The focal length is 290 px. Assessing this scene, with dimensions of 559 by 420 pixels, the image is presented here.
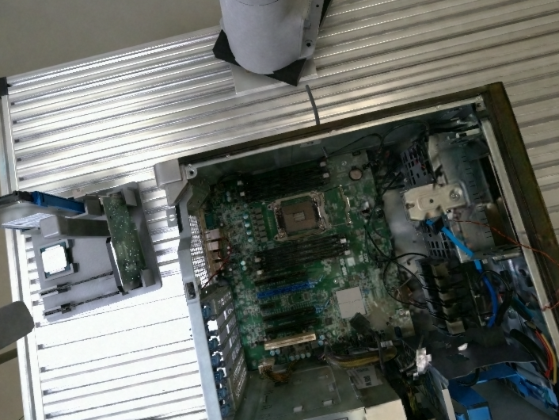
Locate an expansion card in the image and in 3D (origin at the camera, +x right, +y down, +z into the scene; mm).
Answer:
(127, 255), at (-254, 75, 476)

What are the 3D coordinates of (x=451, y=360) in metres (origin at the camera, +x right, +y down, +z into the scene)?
(0.286, 0.249, 0.488)

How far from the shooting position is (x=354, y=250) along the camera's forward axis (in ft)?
1.640

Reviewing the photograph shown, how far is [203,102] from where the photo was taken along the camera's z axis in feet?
1.829

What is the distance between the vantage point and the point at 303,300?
19.53 inches

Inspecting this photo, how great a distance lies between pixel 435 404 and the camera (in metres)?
0.422

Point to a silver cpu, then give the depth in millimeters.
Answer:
(57, 261), 515 millimeters

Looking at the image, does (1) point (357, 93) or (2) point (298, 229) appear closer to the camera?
(2) point (298, 229)

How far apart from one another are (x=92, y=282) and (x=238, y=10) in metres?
0.520

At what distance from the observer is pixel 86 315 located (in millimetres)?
538

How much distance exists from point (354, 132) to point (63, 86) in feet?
1.922

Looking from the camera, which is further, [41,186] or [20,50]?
[20,50]

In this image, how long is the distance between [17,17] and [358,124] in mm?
1461

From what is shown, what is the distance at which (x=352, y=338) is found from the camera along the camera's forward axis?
1.573 ft

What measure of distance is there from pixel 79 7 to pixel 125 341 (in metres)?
1.285

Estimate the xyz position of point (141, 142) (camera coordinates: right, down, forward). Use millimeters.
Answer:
(-270, -133, 554)

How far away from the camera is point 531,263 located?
1.132 feet

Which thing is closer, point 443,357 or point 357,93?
point 443,357

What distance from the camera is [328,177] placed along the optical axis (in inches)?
20.18
